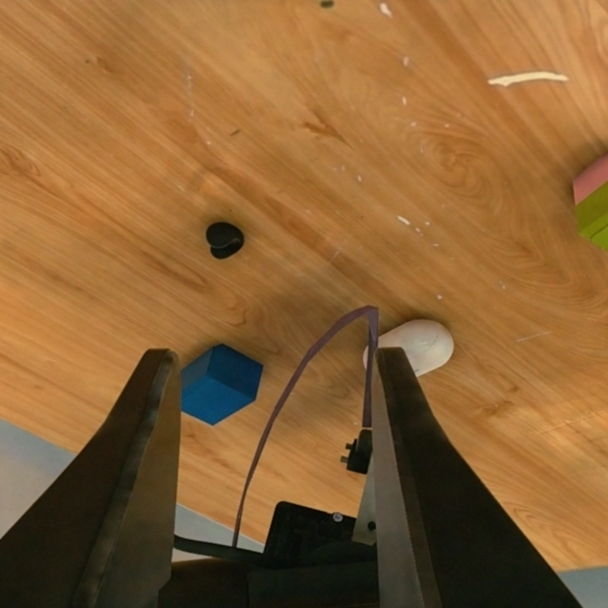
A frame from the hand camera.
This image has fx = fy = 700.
> camera to the blue toy brick at (222, 371) distance pls
Round it. Say it as you would aloud.
fifty-one centimetres
> Which is at less depth: the black wireless earbud at (218, 233) or point (415, 575)?
point (415, 575)
> Which of point (427, 190) and point (594, 78) is at the greater distance from the camera?
point (427, 190)
> What distance is point (525, 266) from the camera at? Round it. Say it as you would aloud.
forty-one centimetres
